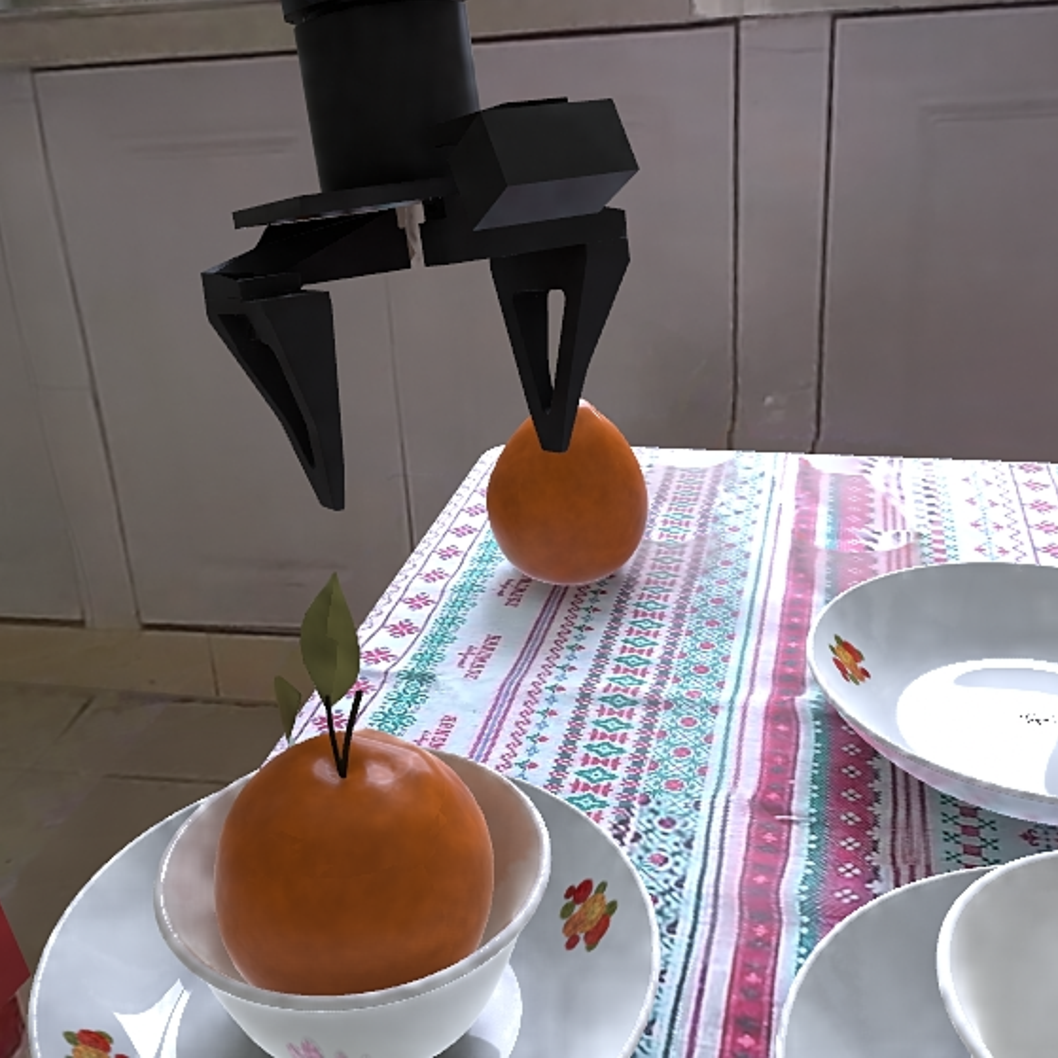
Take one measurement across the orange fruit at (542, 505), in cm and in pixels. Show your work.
Physical size ≈ 7.8 cm
Endpoints: (490, 524), (641, 472)
Size in pixels = sqrt((641 - 490)^2 + (524 - 472)^2) = 160 px
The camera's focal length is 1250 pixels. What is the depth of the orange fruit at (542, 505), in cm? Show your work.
Depth = focal length * physical size / size in pixels = 1250 * 7.8 / 160 = 60.9 cm
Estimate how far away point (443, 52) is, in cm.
39.1
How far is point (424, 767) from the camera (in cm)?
33.8
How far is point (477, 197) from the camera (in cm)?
33.6
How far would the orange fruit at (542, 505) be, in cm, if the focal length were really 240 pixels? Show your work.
Depth = focal length * physical size / size in pixels = 240 * 7.8 / 160 = 11.7 cm
